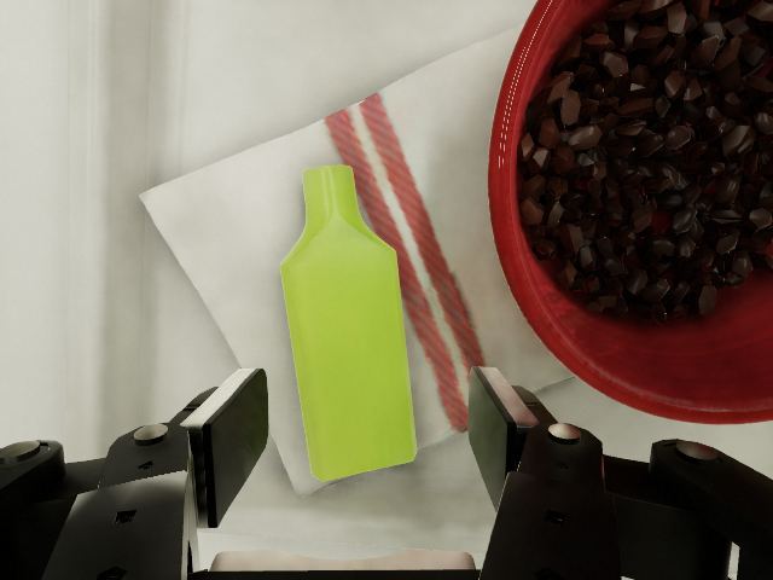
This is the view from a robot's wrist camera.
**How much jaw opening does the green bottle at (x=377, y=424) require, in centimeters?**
4.1 centimeters.

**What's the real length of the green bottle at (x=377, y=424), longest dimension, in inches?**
3.8 inches.

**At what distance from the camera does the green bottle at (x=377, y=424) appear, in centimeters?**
16.9 centimeters.

